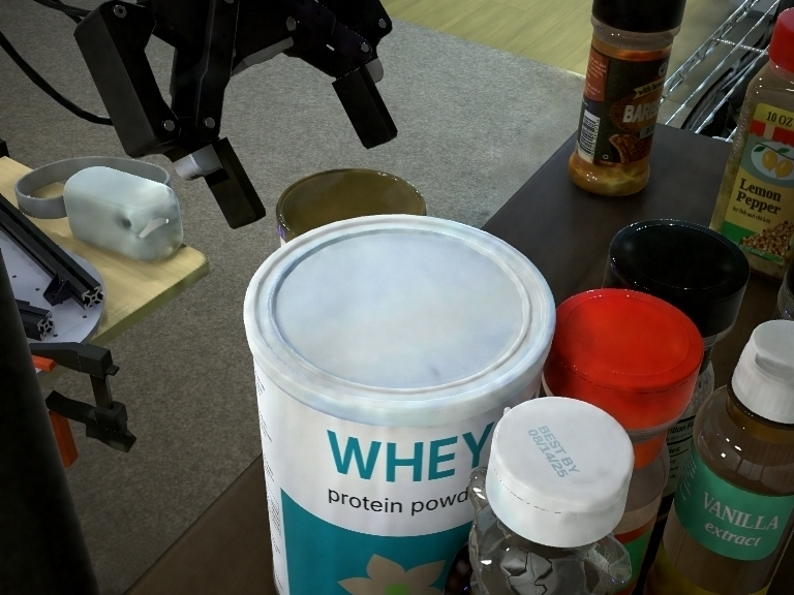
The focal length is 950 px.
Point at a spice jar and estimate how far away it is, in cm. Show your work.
Pixel: (617, 83)
Edges: (582, 101), (658, 112)
Apparent size = √((658 - 582)² + (112 - 101)²) = 77 px
Real size ≈ 4.9 cm
Distance from the camera = focal length · real size / apparent size = 950 · 4.9 / 77 = 60.5 cm
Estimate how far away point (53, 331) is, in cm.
104.8
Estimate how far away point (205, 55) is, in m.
0.395
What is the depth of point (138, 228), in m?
1.134
